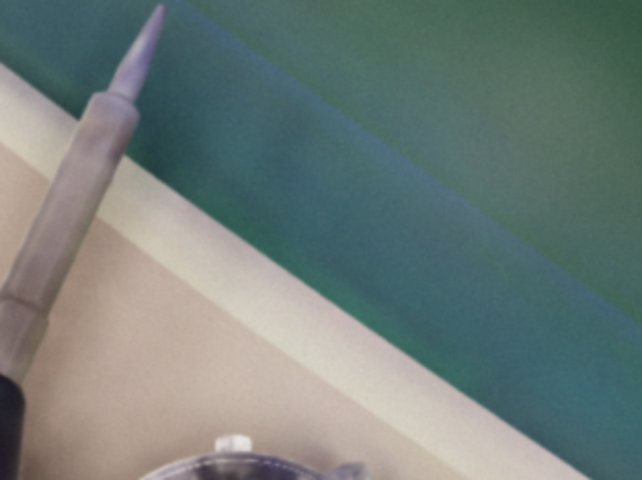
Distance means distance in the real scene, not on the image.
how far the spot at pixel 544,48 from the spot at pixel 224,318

approximately 6.9 cm

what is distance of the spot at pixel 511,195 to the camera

approximately 22.7 cm

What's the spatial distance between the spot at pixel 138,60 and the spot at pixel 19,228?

approximately 3.1 cm

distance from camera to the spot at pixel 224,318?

approximately 21.4 cm

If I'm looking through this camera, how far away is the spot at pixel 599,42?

approximately 23.9 cm

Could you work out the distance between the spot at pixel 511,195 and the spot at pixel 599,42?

approximately 3.2 cm

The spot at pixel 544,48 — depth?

approximately 23.8 cm

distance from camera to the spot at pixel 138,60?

approximately 20.9 cm

